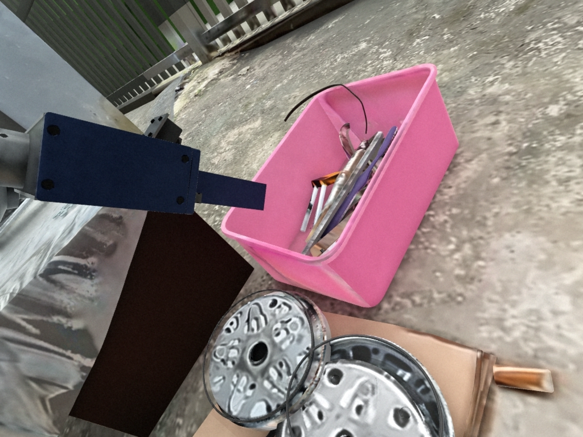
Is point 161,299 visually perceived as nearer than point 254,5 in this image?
Yes

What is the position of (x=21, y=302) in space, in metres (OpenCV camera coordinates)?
(-0.248, 0.077, 0.292)

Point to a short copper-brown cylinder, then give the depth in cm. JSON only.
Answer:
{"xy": [508, 378], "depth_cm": 25.1}

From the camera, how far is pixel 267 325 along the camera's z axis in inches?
13.17

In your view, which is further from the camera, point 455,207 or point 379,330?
point 455,207

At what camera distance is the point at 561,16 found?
0.546 metres

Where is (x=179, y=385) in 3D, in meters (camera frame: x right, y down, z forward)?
(-0.155, 0.231, 0.441)

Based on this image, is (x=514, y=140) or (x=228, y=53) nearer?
(x=514, y=140)

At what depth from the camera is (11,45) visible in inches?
39.05

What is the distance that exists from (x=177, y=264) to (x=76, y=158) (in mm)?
284

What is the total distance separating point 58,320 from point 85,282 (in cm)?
4.1

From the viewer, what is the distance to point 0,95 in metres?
0.979

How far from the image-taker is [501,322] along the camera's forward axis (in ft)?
0.959

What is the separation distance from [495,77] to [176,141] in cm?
53.6

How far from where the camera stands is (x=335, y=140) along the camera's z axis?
576 millimetres

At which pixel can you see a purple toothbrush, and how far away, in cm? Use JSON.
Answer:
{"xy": [348, 201], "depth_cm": 47.5}

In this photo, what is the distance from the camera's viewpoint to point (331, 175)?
536 mm

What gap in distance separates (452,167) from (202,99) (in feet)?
4.792

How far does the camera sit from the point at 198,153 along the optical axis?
0.210 m
